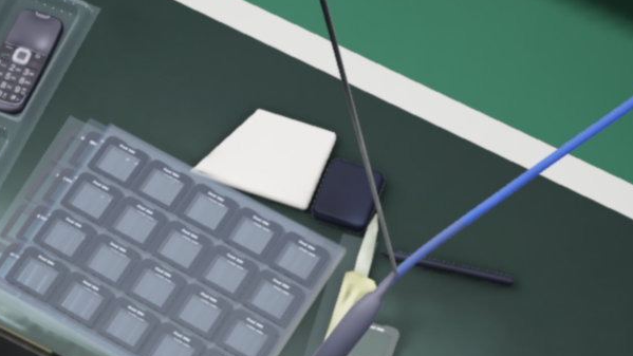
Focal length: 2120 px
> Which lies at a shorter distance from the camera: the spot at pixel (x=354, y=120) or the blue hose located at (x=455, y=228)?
spot at pixel (x=354, y=120)
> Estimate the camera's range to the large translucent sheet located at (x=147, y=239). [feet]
7.0
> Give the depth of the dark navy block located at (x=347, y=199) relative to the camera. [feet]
7.1
